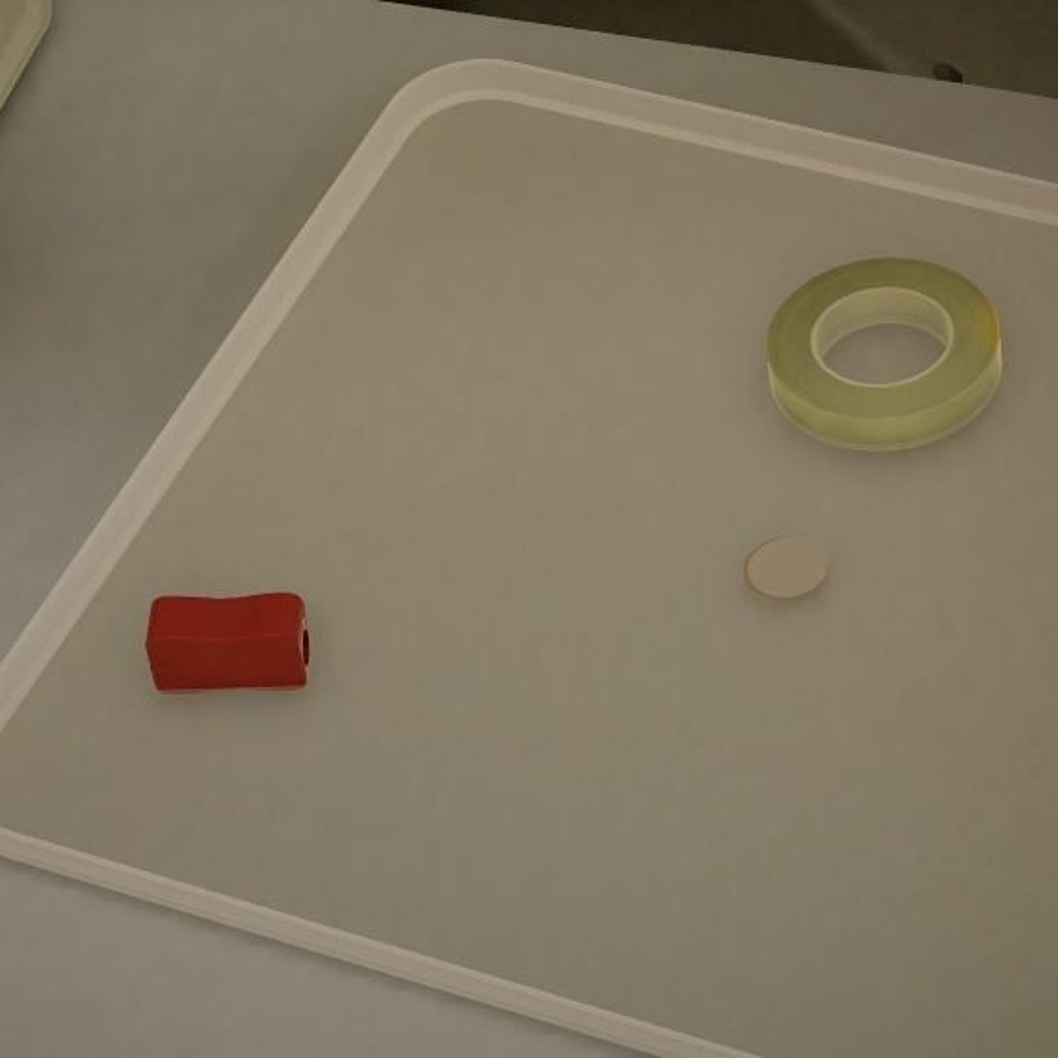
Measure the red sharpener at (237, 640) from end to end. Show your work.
Real span: about 3.6 cm
Opposite edges: (145, 643), (310, 638)
Span in the image = sqrt((310 - 145)^2 + (643 - 638)^2) = 165 px
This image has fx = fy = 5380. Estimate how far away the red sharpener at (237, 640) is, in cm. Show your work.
Distance = focal length * real span / span in the image = 5380 * 3.6 / 165 = 117.4 cm
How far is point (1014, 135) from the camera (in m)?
1.257
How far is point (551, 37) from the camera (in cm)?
130.4
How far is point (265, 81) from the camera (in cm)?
130.8
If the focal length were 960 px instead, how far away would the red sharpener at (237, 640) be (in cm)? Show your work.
Distance = focal length * real span / span in the image = 960 * 3.6 / 165 = 20.9 cm
